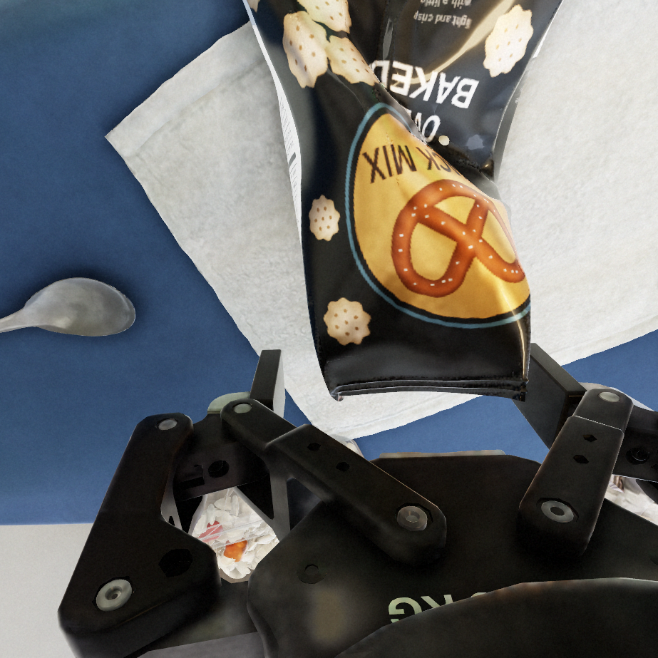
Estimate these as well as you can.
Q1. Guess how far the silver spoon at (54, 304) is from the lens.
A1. roughly 0.225 m

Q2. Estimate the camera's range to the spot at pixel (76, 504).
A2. roughly 0.323 m

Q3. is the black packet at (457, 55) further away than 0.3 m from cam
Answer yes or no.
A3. no

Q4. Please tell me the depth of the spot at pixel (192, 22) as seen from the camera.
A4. roughly 0.172 m

